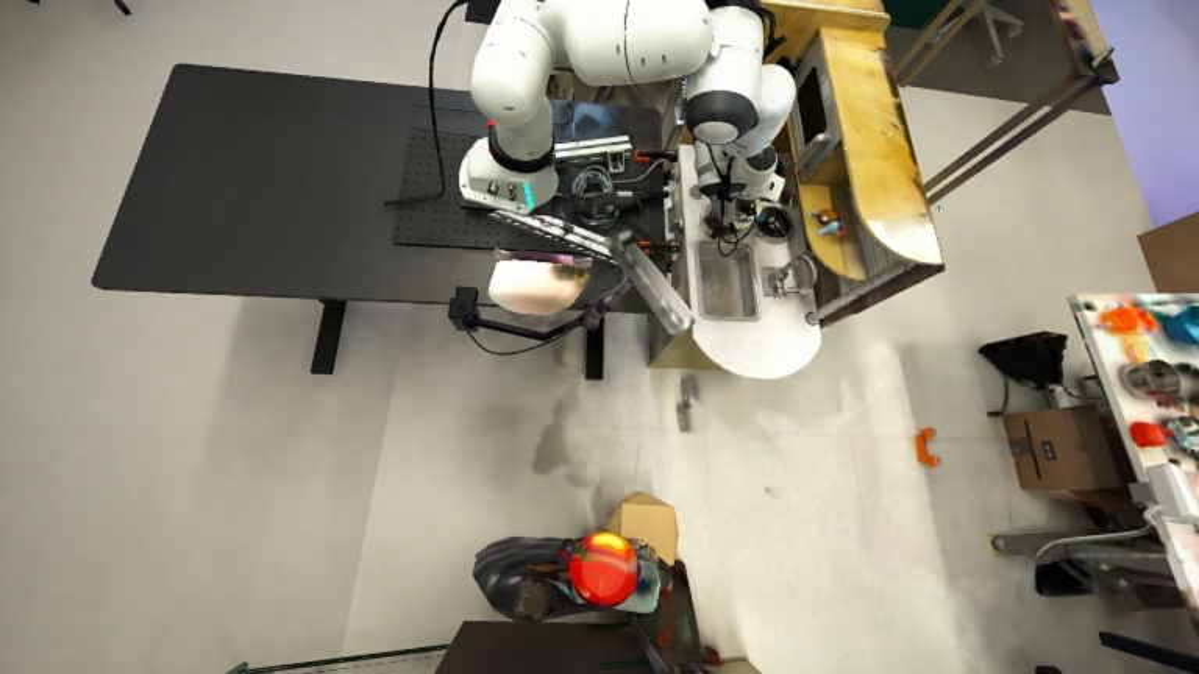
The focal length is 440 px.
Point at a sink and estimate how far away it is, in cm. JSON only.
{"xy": [731, 289], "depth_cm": 135.8}
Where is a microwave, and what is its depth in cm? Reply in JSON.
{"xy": [820, 122], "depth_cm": 105.4}
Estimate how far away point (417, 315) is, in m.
1.73
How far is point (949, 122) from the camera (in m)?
2.38
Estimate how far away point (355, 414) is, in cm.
159.7
